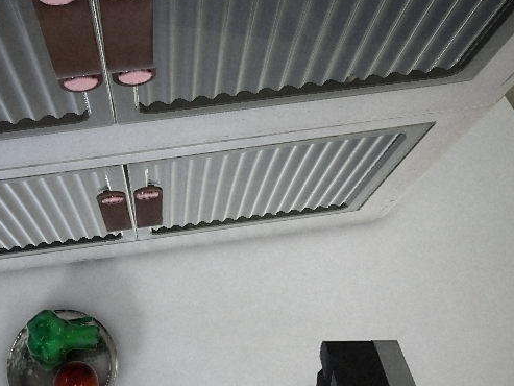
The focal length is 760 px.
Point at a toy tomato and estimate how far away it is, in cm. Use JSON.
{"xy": [72, 378], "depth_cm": 63.1}
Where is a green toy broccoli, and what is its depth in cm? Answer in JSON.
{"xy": [53, 338], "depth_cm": 63.3}
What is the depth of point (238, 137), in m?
0.45
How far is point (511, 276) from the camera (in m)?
0.70
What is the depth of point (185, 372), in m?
0.67
